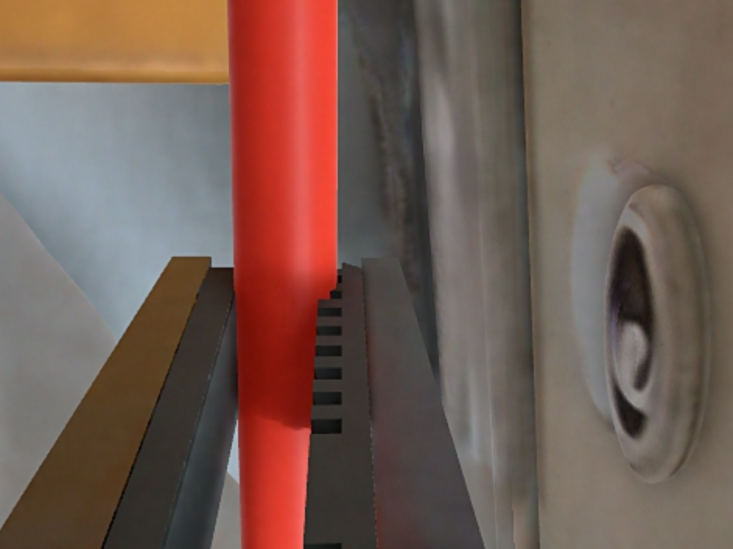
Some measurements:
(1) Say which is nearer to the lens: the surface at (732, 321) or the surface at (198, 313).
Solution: The surface at (198, 313) is nearer.
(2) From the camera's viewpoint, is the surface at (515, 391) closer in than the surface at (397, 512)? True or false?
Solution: False
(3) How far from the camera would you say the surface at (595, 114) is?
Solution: Around 38.2 cm.
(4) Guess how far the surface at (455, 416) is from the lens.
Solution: Looks like 50.1 cm.
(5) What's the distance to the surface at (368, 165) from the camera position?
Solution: The surface at (368, 165) sits about 55.7 cm away.
